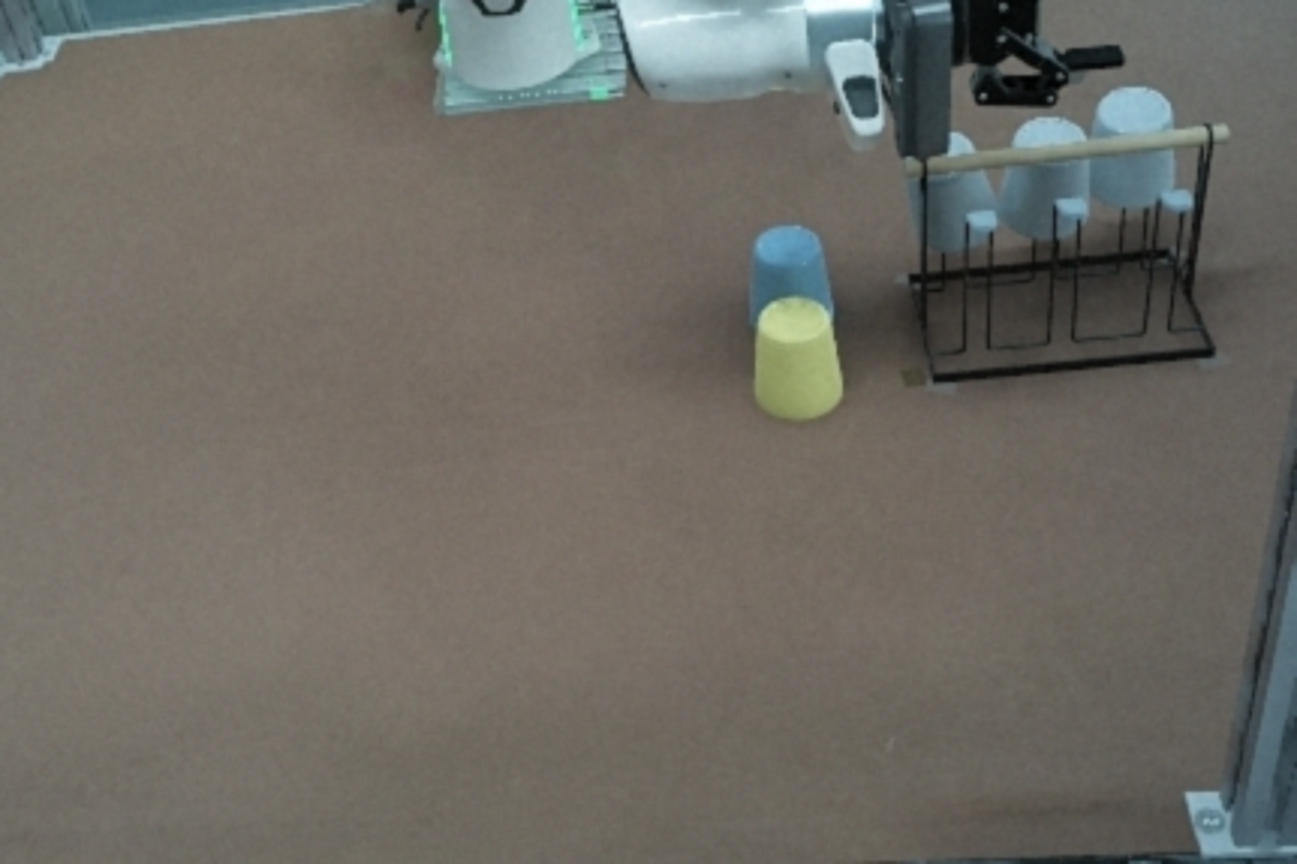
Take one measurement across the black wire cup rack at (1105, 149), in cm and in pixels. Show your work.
Physical size ~ 19.5 cm
Edge pixels: (1061, 141), (1083, 369)
Apparent size = sqrt((1083 - 1061)**2 + (369 - 141)**2) = 229 px
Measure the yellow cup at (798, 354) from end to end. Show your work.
Physical size ~ 10.2 cm
Edge pixels: (798, 298), (798, 421)
Apparent size = 421 - 298 = 123 px
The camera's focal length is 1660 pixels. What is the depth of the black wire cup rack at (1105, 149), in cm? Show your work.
Depth = focal length * physical size / apparent size = 1660 * 19.5 / 229 = 141.4 cm
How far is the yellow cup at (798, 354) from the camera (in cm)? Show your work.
Depth = focal length * physical size / apparent size = 1660 * 10.2 / 123 = 137.7 cm
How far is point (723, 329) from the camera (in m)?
1.480
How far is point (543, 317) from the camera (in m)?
1.532
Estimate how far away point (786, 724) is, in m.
1.150
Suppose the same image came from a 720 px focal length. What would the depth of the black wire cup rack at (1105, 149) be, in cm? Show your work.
Depth = focal length * physical size / apparent size = 720 * 19.5 / 229 = 61.3 cm
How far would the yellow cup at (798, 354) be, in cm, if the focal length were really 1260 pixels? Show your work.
Depth = focal length * physical size / apparent size = 1260 * 10.2 / 123 = 104.5 cm
